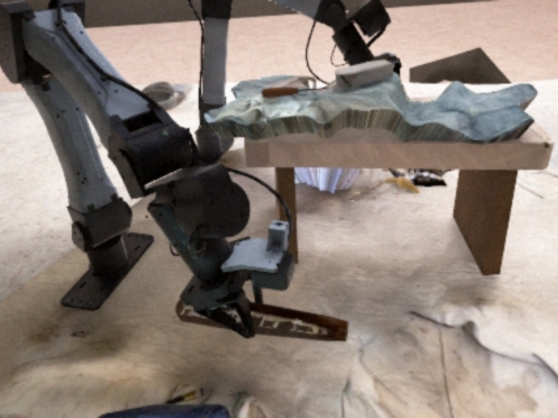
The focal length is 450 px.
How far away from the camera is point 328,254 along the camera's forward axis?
0.800m

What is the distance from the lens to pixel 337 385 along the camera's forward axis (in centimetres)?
56.9

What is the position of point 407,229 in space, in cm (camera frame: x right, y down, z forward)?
(24.3, 3.9, 85.3)

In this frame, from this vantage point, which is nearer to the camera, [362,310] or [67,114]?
[67,114]

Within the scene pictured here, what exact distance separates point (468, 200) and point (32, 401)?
0.732 m

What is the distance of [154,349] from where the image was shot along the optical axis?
2.072 feet

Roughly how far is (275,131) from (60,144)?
12.02 inches

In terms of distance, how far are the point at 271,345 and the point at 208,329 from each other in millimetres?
99

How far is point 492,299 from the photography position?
677mm

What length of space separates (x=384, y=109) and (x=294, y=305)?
1.055ft

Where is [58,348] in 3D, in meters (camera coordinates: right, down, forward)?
(-0.319, 0.201, 0.643)

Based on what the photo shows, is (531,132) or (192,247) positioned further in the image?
(531,132)

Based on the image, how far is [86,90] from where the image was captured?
49.1 cm

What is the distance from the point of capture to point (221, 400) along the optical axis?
55.8 centimetres

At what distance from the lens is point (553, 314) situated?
645mm

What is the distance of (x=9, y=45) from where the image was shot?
53.6 centimetres

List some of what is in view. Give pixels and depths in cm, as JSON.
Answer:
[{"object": "grey-brown block", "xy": [371, 73], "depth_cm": 69.4}, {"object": "dark brown stick", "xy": [276, 323], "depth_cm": 55.2}, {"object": "blue-green cloth", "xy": [314, 110], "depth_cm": 62.3}]

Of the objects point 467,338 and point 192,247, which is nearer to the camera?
point 192,247
